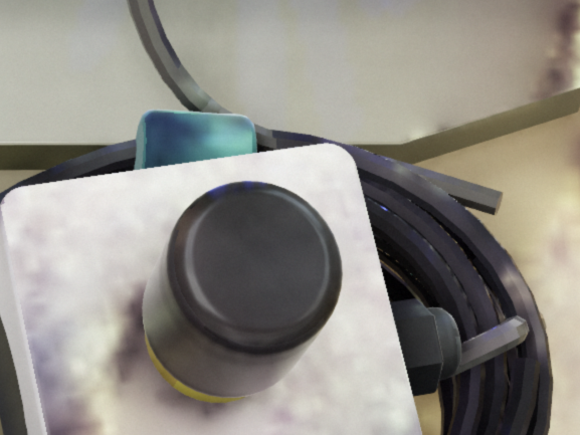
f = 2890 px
far object pixel (358, 70) vs pixel (366, 350) - pixel (358, 70)
sensor-to-pixel (516, 27) distance - 69.3 cm
true distance pixel (469, 433) to pixel (358, 70) - 10.6 cm
